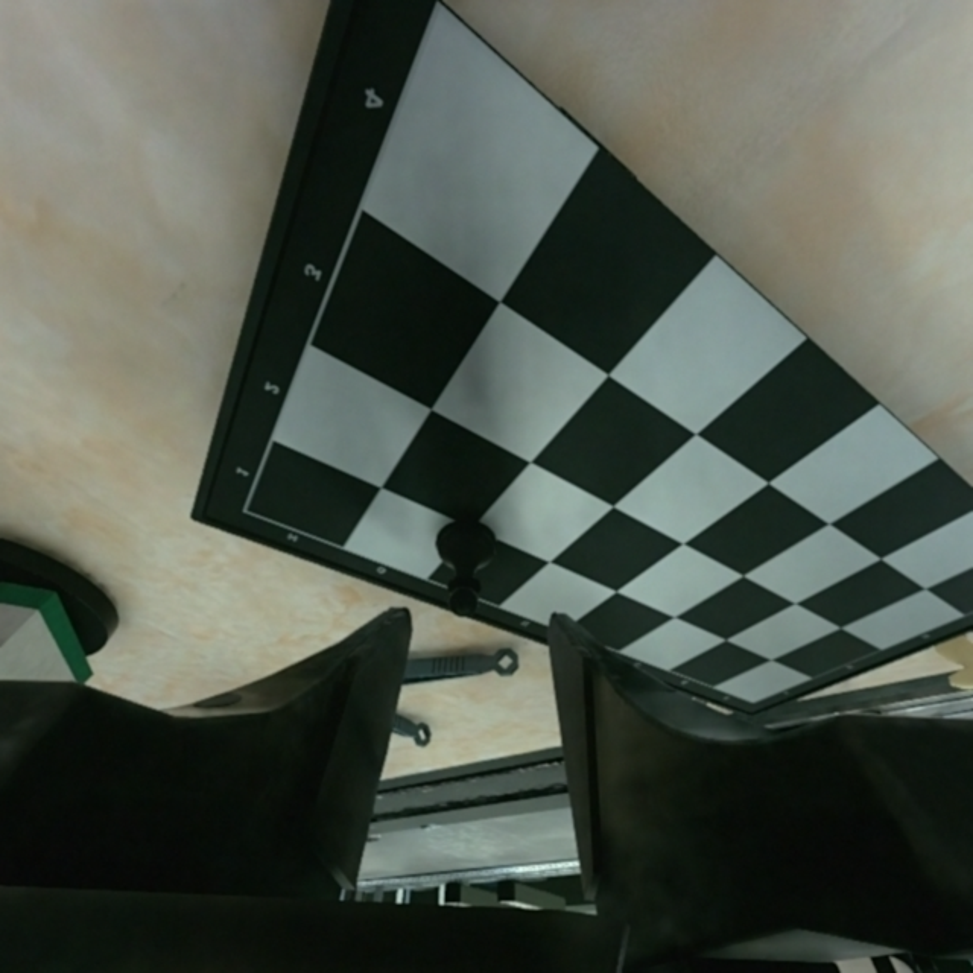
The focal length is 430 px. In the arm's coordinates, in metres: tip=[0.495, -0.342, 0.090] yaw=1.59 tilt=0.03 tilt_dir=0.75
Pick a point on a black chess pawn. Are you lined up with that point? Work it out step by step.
Black chess pawn: pixel (476, 541)
Spot straight below the gripper: (476, 596)
Offset right in the picture ≈ 0.000 m
Offset up in the picture ≈ 0.008 m
Picture right, in the arm's axes = (cos(yaw), sin(yaw)) = (cos(1.59), sin(1.59)) = (-0.019, 1.000)
Picture up, in the arm's axes = (-sin(yaw), cos(yaw)) = (-1.000, -0.019)
Move = offset right * picture right + offset up * picture up = 0.000 * (-0.019, 1.000) + 0.008 * (-1.000, -0.019) = (-0.008, 0.000) m
Target = tip + move = (0.495, -0.342) + (-0.008, 0.000) = (0.487, -0.342) m
Distance to move = sqrt((-0.008)^2 + 0.000^2) = 0.008 m
Lined up (within 0.02 m)? 0.008 < 0.02, so yes
